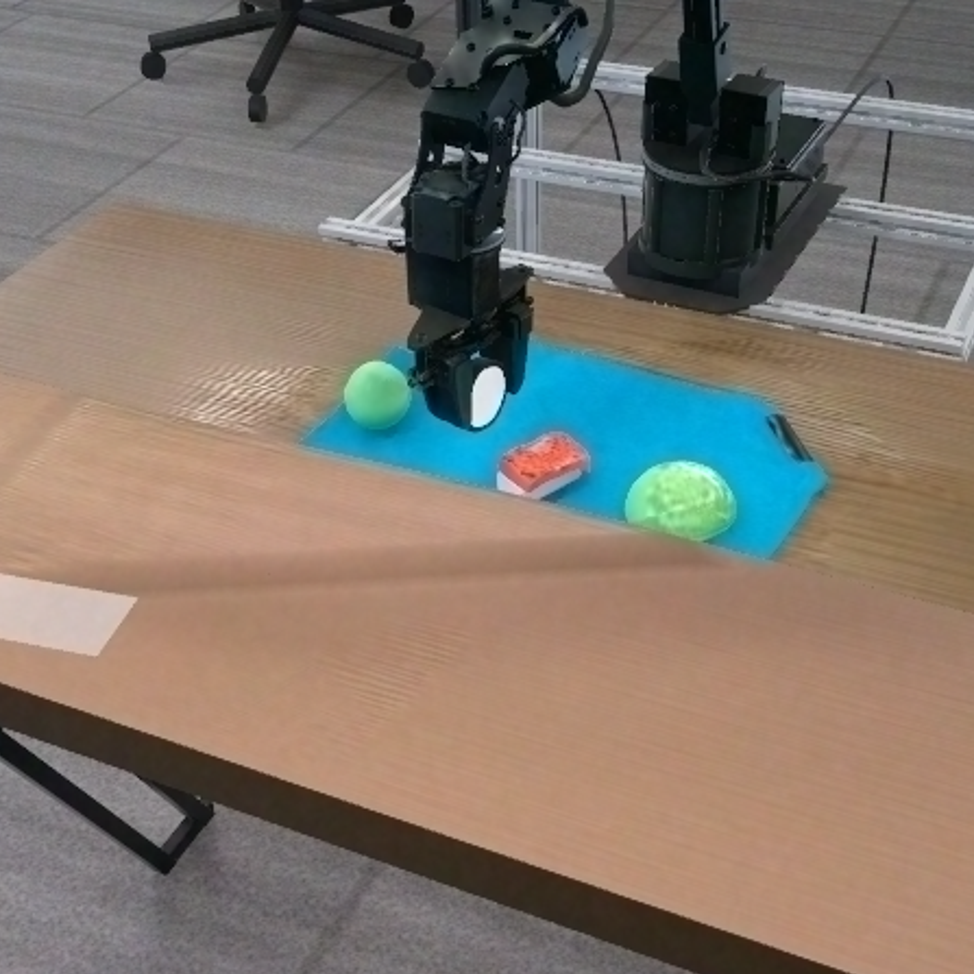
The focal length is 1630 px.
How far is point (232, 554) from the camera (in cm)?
72.7
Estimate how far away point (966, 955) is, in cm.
53.3
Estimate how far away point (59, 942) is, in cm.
162.9
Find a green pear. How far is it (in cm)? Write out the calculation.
Position in the image: (380, 388)
Endpoints: (378, 361), (378, 429)
Size in pixels = 429 - 361 = 68 px
Real size ≈ 4.2 cm
Depth = focal length × real size / size in pixels = 1630 × 4.2 / 68 = 100.7 cm
